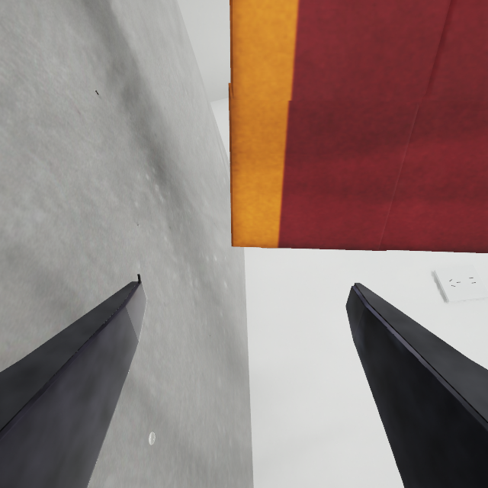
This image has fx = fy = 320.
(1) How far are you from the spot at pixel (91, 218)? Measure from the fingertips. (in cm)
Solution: about 18.8 cm
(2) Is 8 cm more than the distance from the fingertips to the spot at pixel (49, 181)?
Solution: no
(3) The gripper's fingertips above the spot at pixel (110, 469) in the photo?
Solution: yes
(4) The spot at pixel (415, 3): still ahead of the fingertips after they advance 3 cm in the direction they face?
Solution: yes
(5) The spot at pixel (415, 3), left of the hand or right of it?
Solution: right
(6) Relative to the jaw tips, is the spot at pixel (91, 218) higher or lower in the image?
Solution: higher
